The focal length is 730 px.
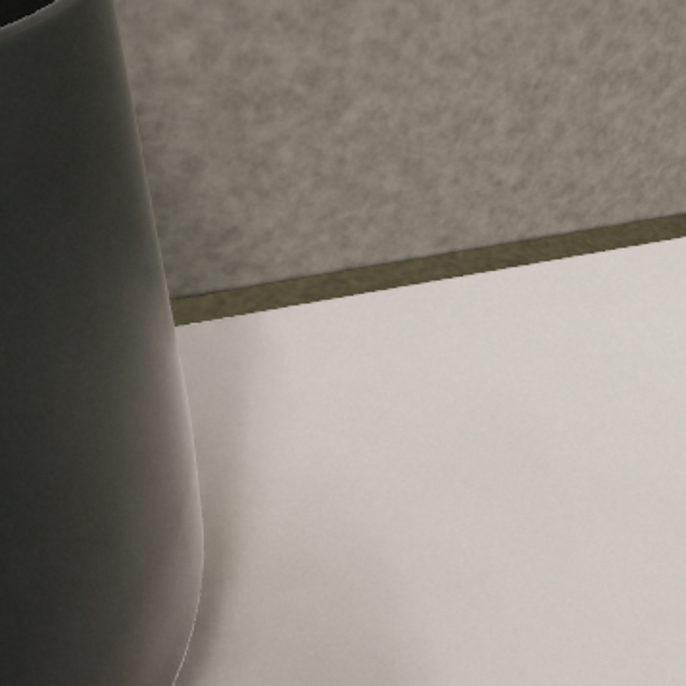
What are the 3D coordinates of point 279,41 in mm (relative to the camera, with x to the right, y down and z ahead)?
(-17, -82, 190)

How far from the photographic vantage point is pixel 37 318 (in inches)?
3.31

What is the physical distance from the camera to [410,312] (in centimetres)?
23.9

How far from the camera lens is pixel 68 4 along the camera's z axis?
3.04 inches

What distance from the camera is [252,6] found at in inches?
7.17

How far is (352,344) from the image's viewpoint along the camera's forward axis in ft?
0.74

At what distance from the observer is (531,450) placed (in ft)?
0.65

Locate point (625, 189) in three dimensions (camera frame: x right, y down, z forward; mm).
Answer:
(110, -60, 268)

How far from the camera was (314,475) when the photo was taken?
19.2 cm

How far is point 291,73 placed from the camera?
0.20 m

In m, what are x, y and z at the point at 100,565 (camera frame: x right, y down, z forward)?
(-0.030, 0.027, 0.110)

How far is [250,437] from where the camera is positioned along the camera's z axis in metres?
0.20

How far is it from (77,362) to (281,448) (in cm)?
10.9
